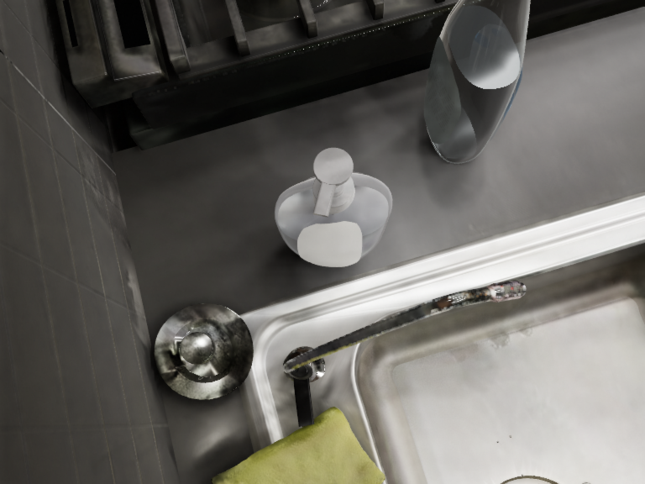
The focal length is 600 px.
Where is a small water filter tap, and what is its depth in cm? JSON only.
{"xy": [293, 363], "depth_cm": 40.0}
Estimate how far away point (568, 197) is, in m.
0.55
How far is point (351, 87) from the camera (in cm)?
58.5
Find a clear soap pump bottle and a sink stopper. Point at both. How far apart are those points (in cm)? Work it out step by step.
Clear soap pump bottle: at (302, 234), depth ≈ 45.5 cm
Sink stopper: at (186, 355), depth ≈ 48.1 cm
Difference across the image ≈ 13.5 cm
Depth difference = 48.1 - 45.5 = 2.6 cm
Distance = √(difference across the image² + depth difference²) = √(13.5² + 2.6²) = 13.7 cm
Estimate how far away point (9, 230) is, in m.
0.32
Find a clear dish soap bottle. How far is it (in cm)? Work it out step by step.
Pixel: (455, 127)
Edge pixels: (428, 71), (518, 86)
Size in pixels = √((518 - 428)² + (86 - 71)²) = 91 px
Real size ≈ 7.8 cm
Depth = focal length × real size / size in pixels = 600 × 7.8 / 91 = 51.4 cm
